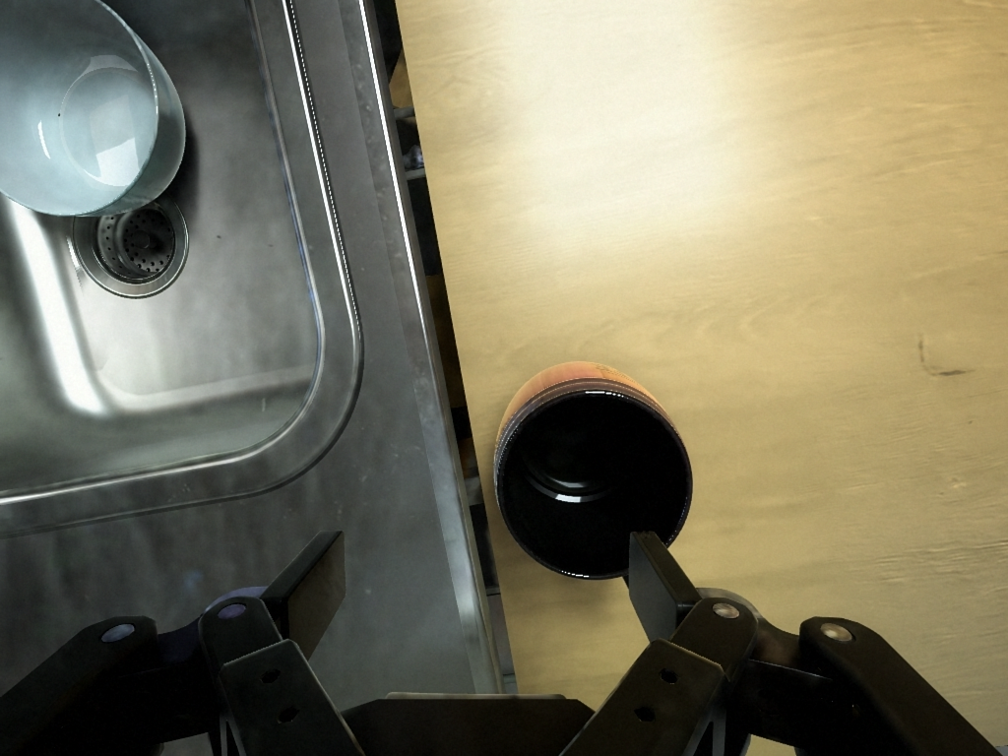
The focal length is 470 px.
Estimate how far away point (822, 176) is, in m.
0.28
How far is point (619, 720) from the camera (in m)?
0.06
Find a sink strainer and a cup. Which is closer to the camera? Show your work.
Sink strainer: at (152, 233), depth ≈ 48.3 cm
Cup: at (590, 419), depth ≈ 29.8 cm
Compare the depths: 29.8 < 48.3
Closer: cup
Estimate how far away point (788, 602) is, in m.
0.31
